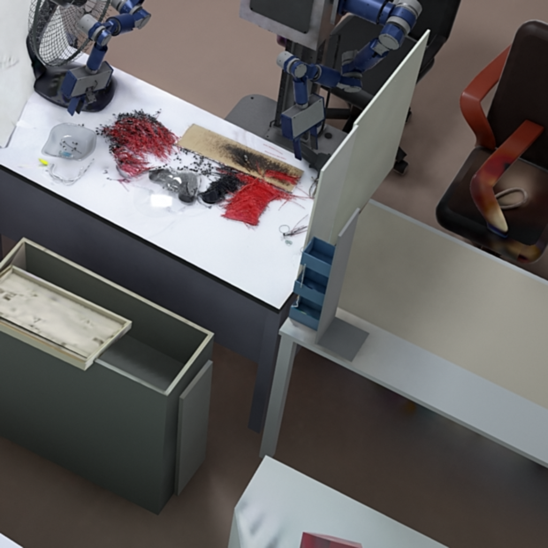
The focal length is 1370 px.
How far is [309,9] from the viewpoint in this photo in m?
4.228

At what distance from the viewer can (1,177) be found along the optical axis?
4.430 meters

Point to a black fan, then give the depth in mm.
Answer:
[52, 71], 4556 mm

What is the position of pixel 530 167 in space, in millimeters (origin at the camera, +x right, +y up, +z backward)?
(929, 386, -4983)

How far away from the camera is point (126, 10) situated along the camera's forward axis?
436.4cm

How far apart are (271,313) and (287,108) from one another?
42.78 inches

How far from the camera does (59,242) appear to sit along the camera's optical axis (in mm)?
4521

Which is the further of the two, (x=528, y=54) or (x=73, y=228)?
(x=528, y=54)

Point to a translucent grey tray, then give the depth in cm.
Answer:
(69, 129), 445.6 cm

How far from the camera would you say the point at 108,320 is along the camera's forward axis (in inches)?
162.88

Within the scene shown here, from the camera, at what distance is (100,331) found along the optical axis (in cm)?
409.2

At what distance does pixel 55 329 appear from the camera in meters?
4.059

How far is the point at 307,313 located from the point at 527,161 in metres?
1.336

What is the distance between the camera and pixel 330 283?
12.557 feet

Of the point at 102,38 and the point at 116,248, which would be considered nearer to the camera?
the point at 102,38

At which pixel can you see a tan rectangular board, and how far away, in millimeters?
[229,148], 4490 millimeters

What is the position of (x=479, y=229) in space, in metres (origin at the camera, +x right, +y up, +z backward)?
(0.714, 0.154, -4.776)

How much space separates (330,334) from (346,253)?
1.073 ft

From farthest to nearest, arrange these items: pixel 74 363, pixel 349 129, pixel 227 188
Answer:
pixel 349 129, pixel 227 188, pixel 74 363

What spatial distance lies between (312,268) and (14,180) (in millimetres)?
1103
